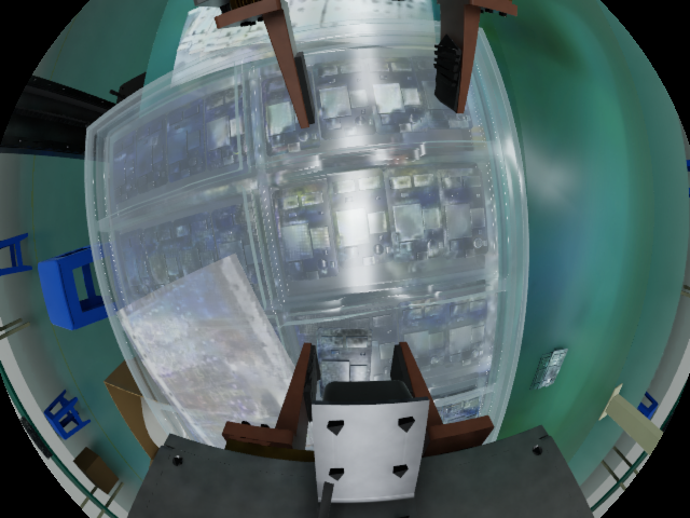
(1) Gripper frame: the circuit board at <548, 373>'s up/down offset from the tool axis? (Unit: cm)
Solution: down by 12.6
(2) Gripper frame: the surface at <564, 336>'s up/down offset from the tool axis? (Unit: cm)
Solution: down by 7.5
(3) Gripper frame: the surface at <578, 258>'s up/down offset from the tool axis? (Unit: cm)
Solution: up by 3.0
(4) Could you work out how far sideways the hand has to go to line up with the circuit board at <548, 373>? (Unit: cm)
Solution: right by 27.2
